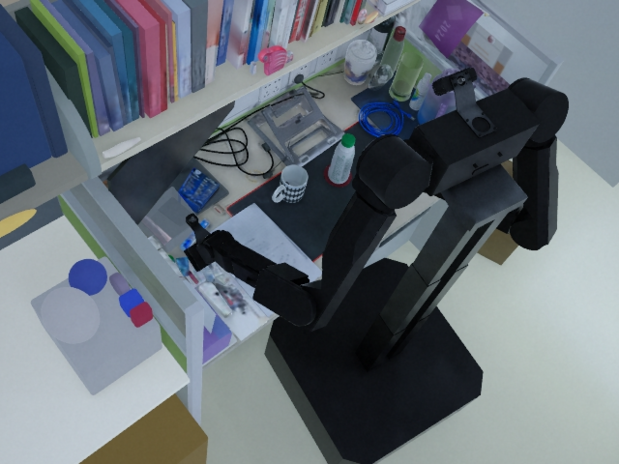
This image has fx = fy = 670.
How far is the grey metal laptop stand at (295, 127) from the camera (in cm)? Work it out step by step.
True size ≈ 20.9 cm
Opposite edges: (271, 149), (319, 107)
Size in pixels = √((319 - 271)² + (149 - 107)²) = 64 px
Depth = focal length · true size / size in pixels = 670 · 20.9 / 64 = 218.8 cm
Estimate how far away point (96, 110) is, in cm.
134.9
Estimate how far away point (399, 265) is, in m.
2.537
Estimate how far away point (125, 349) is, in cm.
156.1
